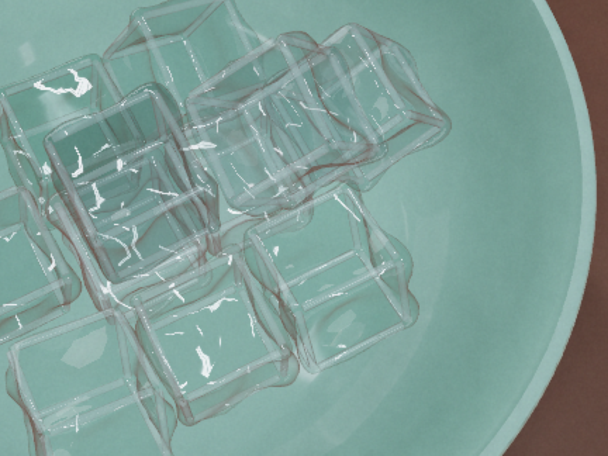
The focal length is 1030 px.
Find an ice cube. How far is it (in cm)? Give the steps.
Location: (148, 156)
Opposite edges: (99, 112), (171, 256)
Size in pixels = sqrt((171 - 99)^2 + (256 - 112)^2) = 161 px
True size: about 2.7 cm
Depth = focal length * true size / size in pixels = 1030 * 2.7 / 161 = 17.3 cm
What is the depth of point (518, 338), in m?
0.157
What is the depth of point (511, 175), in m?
0.176
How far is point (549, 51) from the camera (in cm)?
16.0
